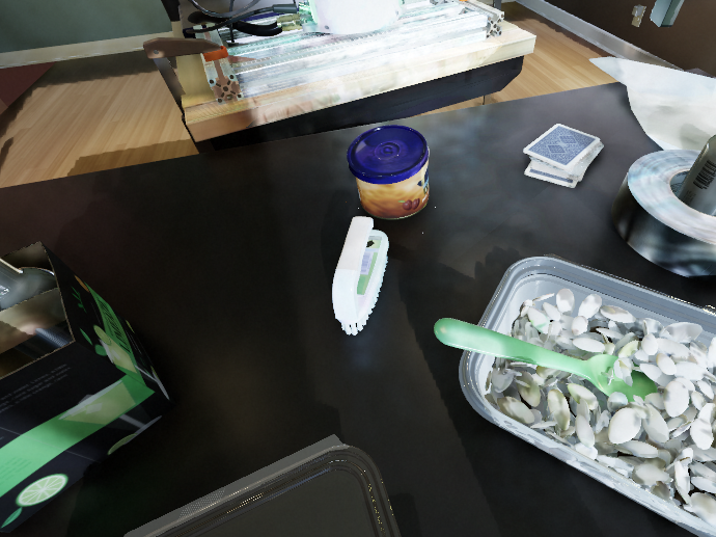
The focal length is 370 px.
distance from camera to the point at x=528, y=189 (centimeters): 41.8
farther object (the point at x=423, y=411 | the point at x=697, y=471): point at x=423, y=411
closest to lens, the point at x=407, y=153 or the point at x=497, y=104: point at x=407, y=153
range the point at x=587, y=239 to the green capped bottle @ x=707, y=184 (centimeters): 11.1
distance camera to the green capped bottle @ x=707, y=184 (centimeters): 28.8
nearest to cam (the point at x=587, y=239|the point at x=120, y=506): point at x=120, y=506
